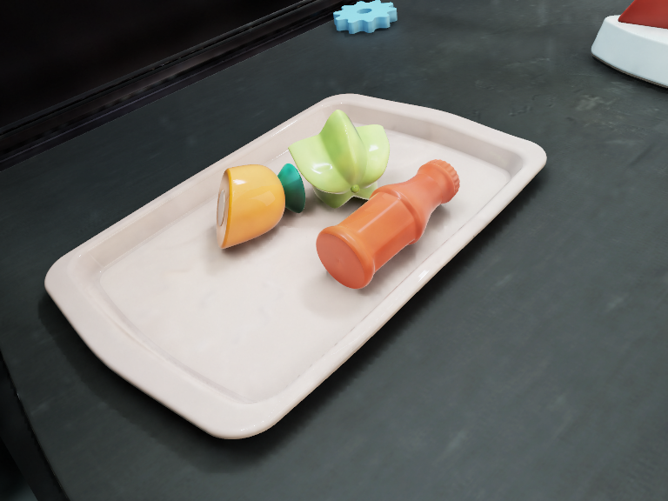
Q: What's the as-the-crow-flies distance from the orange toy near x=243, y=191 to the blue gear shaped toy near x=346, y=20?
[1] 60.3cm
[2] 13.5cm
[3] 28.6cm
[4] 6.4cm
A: 3
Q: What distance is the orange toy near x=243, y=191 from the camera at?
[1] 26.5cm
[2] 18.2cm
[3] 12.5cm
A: 1
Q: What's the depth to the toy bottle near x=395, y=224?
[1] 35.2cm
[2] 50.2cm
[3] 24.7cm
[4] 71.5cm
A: 3
